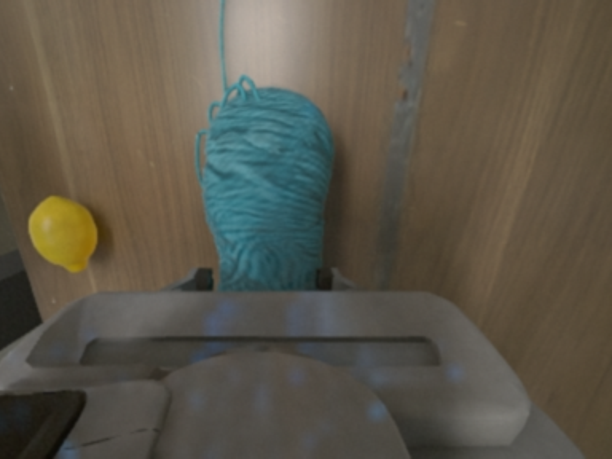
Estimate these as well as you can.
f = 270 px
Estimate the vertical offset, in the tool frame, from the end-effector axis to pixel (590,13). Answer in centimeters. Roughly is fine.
18 centimeters up
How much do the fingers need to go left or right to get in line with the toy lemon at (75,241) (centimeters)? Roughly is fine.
20 centimeters left
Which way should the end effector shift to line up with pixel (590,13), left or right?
Right
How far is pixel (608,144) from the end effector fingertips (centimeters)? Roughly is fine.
Around 28 centimeters
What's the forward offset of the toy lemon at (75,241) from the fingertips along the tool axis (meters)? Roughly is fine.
Around 0.09 meters
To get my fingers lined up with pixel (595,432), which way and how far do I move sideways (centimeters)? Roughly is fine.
34 centimeters right
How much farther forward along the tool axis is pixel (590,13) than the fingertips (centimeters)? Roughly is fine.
Around 4 centimeters
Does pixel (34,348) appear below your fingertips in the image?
Yes
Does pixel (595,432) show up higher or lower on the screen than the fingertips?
Lower
